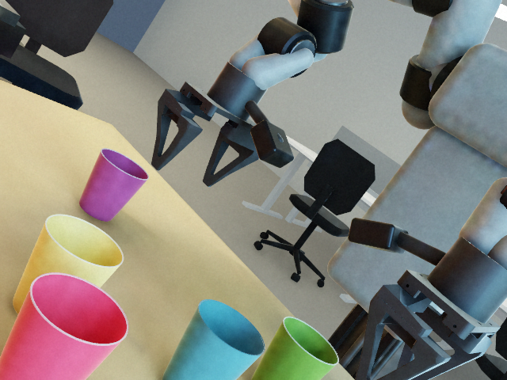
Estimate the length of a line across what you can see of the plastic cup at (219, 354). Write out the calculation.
Real size ≈ 7.0 cm
Endpoints: (182, 336), (247, 368)
Apparent size = √((247 - 182)² + (368 - 336)²) = 72 px
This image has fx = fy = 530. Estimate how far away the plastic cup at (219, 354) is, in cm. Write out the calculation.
Distance = focal length · real size / apparent size = 530 · 7.0 / 72 = 51.5 cm
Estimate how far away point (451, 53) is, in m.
0.78
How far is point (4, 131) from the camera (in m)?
0.83
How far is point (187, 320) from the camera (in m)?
0.66
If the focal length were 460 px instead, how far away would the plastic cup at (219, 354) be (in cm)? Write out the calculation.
Distance = focal length · real size / apparent size = 460 · 7.0 / 72 = 44.7 cm
